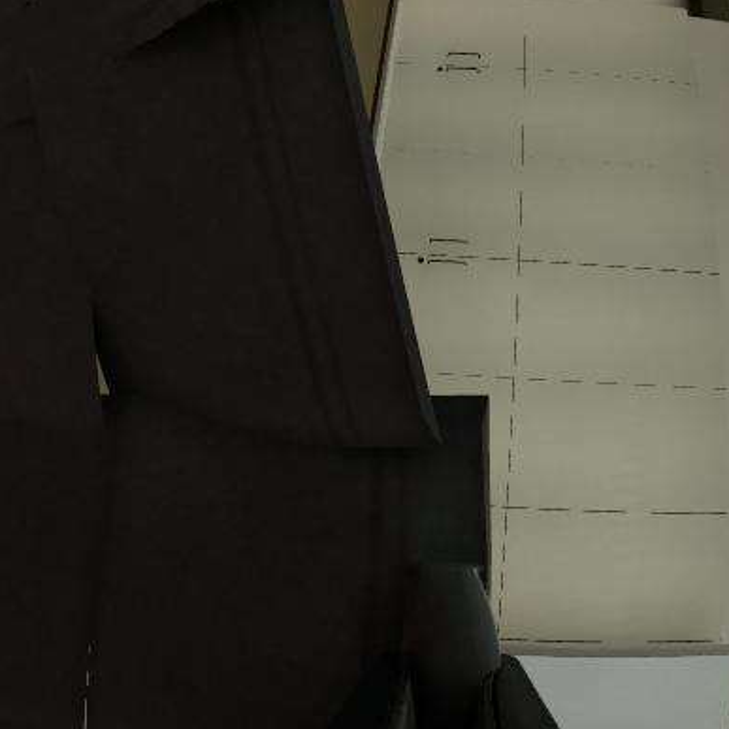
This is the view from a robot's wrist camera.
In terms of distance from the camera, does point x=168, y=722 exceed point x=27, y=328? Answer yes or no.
no

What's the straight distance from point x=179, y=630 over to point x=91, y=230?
My estimate is 7.9 cm.

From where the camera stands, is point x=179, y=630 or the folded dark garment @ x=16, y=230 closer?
Closer: point x=179, y=630

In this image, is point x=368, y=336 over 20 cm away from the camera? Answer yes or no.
no

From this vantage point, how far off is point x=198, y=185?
About 11.5 cm.

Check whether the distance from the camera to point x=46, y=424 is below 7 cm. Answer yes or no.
no

